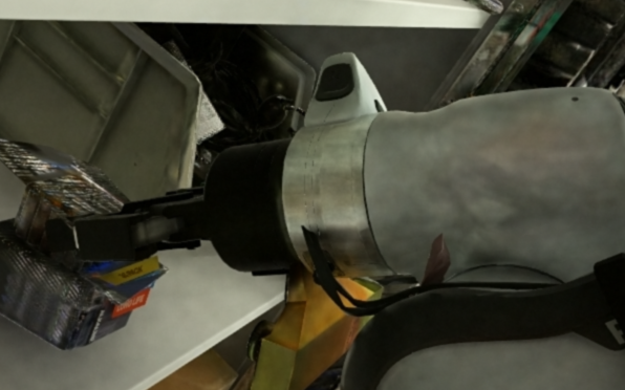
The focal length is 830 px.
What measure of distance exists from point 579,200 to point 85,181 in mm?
335

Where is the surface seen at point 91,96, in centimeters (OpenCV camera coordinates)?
(-18.5, -8.2, 68.7)

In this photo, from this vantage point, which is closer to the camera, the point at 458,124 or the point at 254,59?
the point at 458,124

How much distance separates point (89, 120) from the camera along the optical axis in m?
0.691

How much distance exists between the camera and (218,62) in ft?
2.559

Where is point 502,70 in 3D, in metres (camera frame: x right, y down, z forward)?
(0.159, -0.104, 0.708)

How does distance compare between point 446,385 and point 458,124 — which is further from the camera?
point 458,124

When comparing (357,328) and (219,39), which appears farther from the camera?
(219,39)

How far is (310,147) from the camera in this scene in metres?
0.437

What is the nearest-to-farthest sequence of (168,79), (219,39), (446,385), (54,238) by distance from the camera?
1. (446,385)
2. (54,238)
3. (168,79)
4. (219,39)

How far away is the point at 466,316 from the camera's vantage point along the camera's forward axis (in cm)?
32.3

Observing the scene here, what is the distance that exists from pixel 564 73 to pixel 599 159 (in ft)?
1.457

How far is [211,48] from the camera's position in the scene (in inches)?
30.44

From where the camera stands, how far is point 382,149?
417 mm

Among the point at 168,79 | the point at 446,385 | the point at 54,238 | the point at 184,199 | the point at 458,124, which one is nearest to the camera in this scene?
the point at 446,385

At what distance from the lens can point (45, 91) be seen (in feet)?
2.320

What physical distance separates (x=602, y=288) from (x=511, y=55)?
430 millimetres

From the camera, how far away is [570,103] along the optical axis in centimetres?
38.6

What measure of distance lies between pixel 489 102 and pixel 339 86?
0.323ft

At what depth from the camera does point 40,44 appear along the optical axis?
0.702 m

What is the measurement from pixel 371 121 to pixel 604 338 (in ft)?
0.568

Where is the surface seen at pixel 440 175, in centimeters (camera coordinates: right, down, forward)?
(6.0, -0.9, 39.8)

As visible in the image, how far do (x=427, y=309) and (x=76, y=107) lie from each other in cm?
45.4
